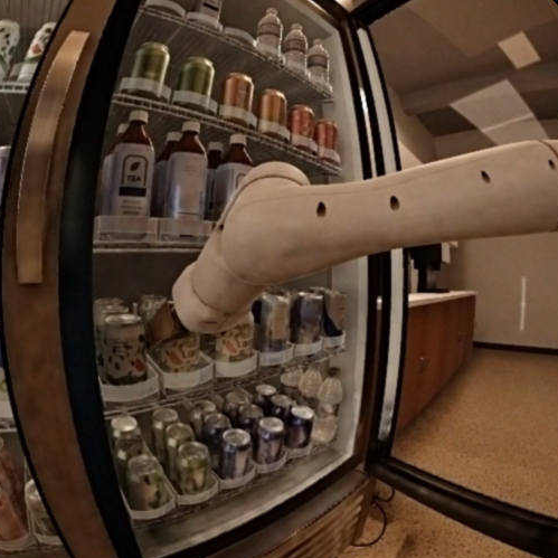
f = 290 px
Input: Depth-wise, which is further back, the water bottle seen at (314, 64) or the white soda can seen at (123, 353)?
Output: The water bottle
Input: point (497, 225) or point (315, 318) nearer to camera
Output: Point (497, 225)
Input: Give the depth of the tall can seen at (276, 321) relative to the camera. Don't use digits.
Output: Twenty-one inches
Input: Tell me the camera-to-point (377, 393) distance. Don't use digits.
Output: Twenty-five inches
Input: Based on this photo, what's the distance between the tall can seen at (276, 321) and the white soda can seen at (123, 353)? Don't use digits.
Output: Eleven inches
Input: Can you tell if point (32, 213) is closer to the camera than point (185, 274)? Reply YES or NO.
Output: YES
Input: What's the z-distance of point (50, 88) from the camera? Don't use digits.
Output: Six inches
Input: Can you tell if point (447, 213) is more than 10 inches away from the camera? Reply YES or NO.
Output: NO
